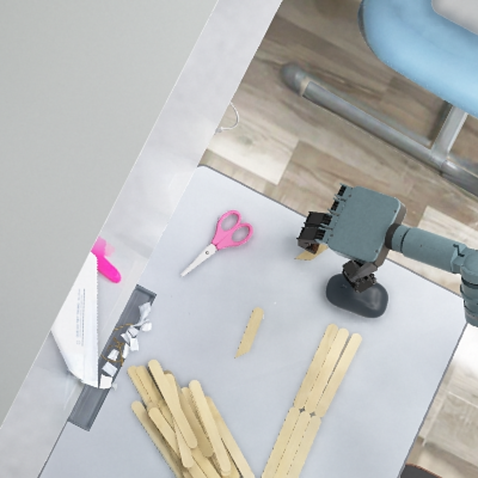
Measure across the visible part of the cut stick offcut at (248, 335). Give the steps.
Actual span ≈ 8.0 cm
Edge pixels: (241, 354), (259, 308)
Span in pixels = √((259 - 241)² + (354 - 308)²) = 49 px
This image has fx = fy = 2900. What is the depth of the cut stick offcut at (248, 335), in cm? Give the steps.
Depth = focal length × actual span / span in pixels = 2900 × 8.0 / 49 = 473.5 cm
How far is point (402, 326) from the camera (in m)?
4.55
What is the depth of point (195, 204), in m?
4.52
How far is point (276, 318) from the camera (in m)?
4.50
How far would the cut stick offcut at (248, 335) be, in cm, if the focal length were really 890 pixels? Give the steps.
Depth = focal length × actual span / span in pixels = 890 × 8.0 / 49 = 145.3 cm
